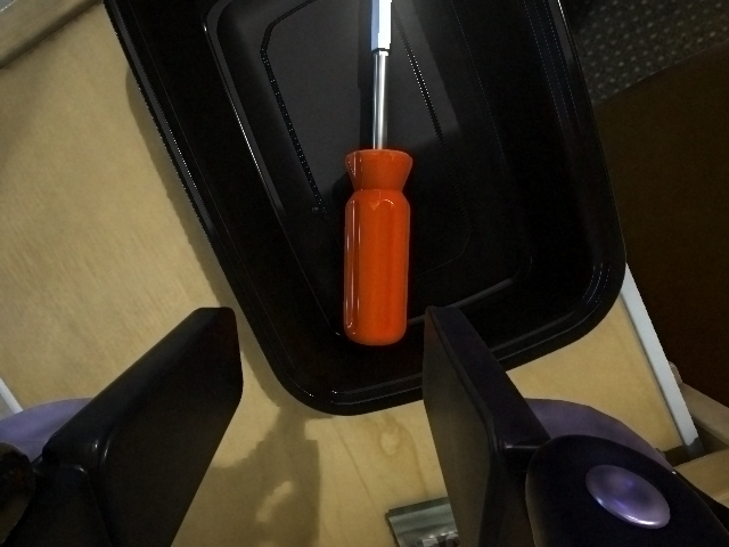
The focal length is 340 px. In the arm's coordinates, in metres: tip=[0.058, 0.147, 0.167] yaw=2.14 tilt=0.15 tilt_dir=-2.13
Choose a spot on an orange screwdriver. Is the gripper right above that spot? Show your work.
Orange screwdriver: at (379, 195)
Spot straight below the gripper: (360, 279)
Gap right in the image ≈ 0.008 m
Gap up in the image ≈ 0.036 m
Image right, in the arm's axes = (cos(yaw), sin(yaw)) = (cos(2.14), sin(2.14)) = (-0.539, 0.842)
Image up, in the arm's axes = (-sin(yaw), cos(yaw)) = (-0.842, -0.539)
Move = gap right × image right + gap up × image up = 0.008 × (-0.539, 0.842) + 0.036 × (-0.842, -0.539) = (-0.035, -0.013) m
New position = tip + move = (0.058, 0.147) + (-0.035, -0.013) = (0.023, 0.134) m
Length of the move = √((-0.035)² + (-0.013)²) = 0.037 m
Lined up (within 0.02 m)? 0.037 ≥ 0.02, so no
